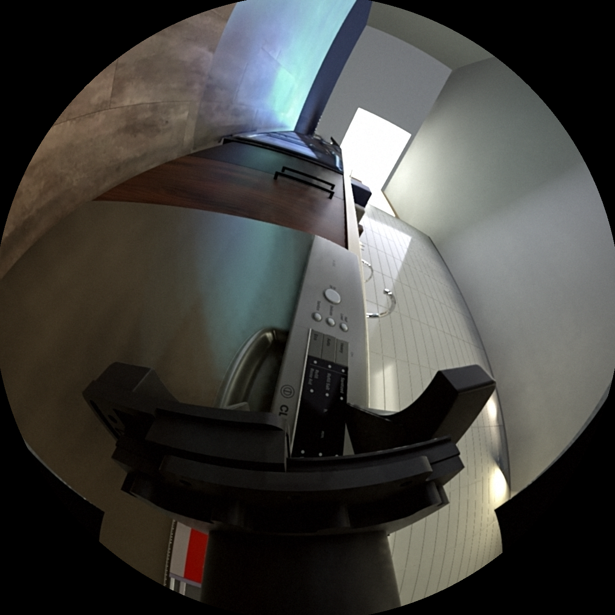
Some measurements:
### Is the cabinet door near (x=280, y=163) more than 200 cm from where the picture was taken?
[a] No
[b] Yes
a

### Is point (x=68, y=281) more than 40 cm from where the picture was taken?
[a] No
[b] Yes
a

### Is point (x=257, y=379) more than 30 cm from where the picture was taken?
[a] Yes
[b] No
b

### Is point (x=343, y=231) more than 100 cm from where the picture was taken?
[a] No
[b] Yes
a

### Is point (x=224, y=279) more than 10 cm from where the picture was taken?
[a] Yes
[b] No
a

### Is point (x=219, y=236) more than 67 cm from where the picture was taken?
[a] Yes
[b] No
b

